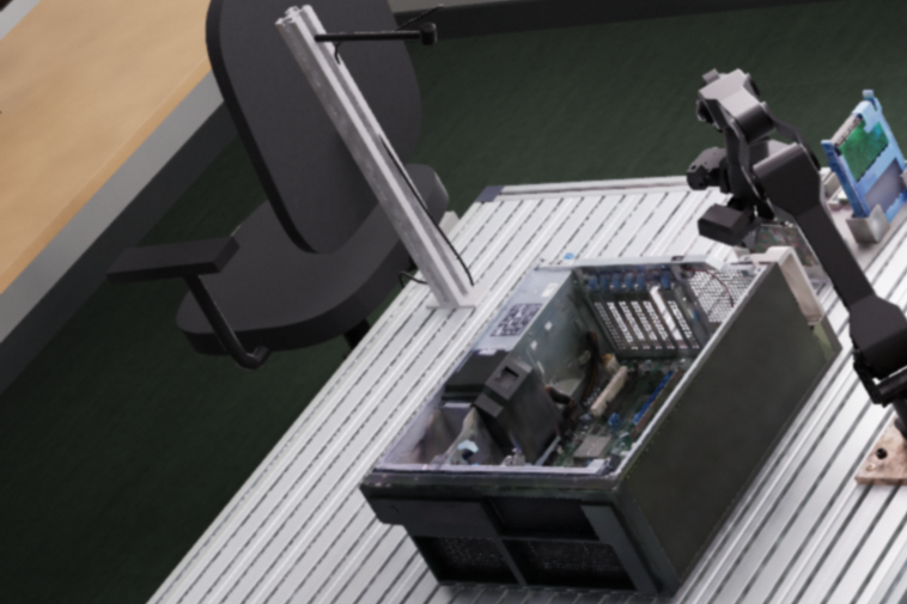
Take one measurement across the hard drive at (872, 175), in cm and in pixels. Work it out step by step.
True span ≈ 15.4 cm
Edge pixels: (847, 119), (892, 219)
Apparent span = √((892 − 847)² + (219 − 119)²) = 110 px
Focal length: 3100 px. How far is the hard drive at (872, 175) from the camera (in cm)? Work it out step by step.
Distance = focal length × true span ÷ apparent span = 3100 × 15.4 ÷ 110 = 434.0 cm
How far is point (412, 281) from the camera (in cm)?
463.0
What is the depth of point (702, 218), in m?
4.058
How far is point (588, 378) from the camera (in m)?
4.103
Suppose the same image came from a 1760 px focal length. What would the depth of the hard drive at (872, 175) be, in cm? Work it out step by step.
Distance = focal length × true span ÷ apparent span = 1760 × 15.4 ÷ 110 = 246.4 cm
